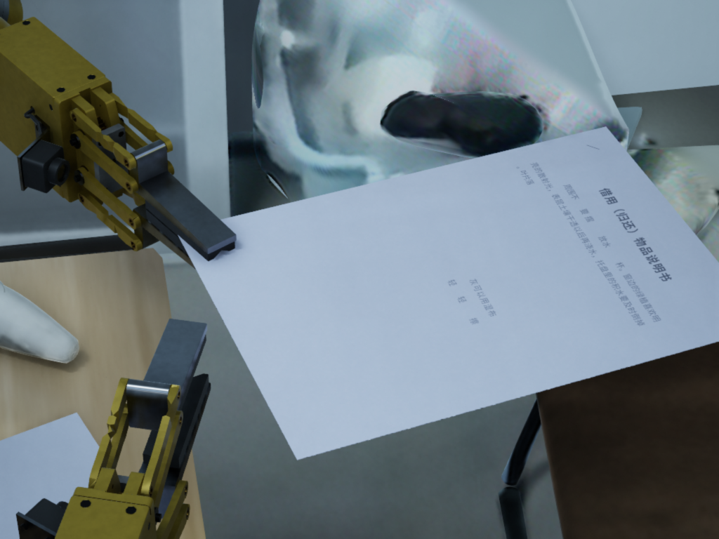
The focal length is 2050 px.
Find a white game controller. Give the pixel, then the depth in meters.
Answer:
(25, 336), 1.588 meters

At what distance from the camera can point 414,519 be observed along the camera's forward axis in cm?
246.9

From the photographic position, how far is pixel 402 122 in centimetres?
263.5

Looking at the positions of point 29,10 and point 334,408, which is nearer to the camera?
point 334,408

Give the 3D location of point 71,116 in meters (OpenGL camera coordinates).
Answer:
(-0.182, 0.097, -1.295)

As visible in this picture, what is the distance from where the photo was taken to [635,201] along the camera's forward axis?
1.287m

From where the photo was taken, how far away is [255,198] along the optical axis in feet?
9.625

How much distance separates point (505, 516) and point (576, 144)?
1199 mm

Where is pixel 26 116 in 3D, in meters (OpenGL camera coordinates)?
(-0.215, 0.099, -1.323)

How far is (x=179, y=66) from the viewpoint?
8.818 ft

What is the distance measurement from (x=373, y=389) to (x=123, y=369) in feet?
1.607

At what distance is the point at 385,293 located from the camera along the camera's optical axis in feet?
3.992

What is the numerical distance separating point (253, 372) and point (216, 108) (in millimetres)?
1591

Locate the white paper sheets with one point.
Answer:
[342,309]

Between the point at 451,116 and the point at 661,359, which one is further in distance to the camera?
the point at 451,116

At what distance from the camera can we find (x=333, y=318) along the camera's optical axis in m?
1.200

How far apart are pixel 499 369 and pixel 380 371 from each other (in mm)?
68

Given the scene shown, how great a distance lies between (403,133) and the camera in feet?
8.627

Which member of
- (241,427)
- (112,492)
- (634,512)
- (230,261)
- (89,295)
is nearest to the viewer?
(112,492)
